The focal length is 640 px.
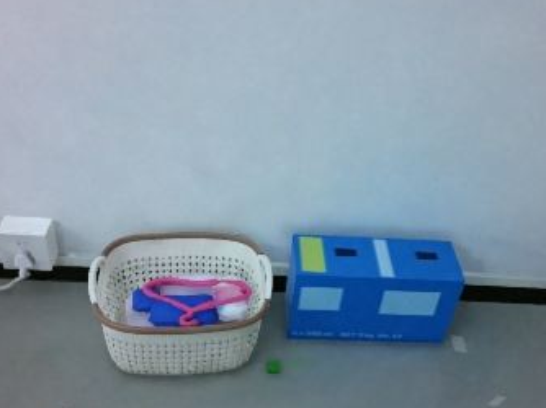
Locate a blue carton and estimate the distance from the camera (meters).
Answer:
(339, 309), 1.168 meters

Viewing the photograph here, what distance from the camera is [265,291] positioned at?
1.092m

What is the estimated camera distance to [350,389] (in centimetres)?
113.3

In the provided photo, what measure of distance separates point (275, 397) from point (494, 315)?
0.506 m

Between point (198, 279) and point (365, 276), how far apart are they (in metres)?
0.304

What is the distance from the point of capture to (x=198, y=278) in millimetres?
1181

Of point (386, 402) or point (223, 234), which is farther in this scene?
point (223, 234)

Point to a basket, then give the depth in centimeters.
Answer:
(136,364), 108.3 centimeters

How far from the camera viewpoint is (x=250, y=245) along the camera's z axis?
1.191 meters

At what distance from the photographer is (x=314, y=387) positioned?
3.707ft

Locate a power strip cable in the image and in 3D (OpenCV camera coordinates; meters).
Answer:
(26, 260), at (-0.442, 0.102, 1.171)

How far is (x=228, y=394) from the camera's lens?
1106mm

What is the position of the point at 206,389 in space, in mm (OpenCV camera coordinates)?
(-114, 322, 1111)

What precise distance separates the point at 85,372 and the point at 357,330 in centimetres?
49.4

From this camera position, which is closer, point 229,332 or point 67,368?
point 229,332

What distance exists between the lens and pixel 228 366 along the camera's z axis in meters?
1.117

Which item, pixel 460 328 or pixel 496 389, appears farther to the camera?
pixel 460 328

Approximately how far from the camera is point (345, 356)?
119.1 cm

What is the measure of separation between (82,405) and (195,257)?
1.073ft

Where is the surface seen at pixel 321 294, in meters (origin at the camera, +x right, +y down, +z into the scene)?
(0.087, 0.163, 1.144)
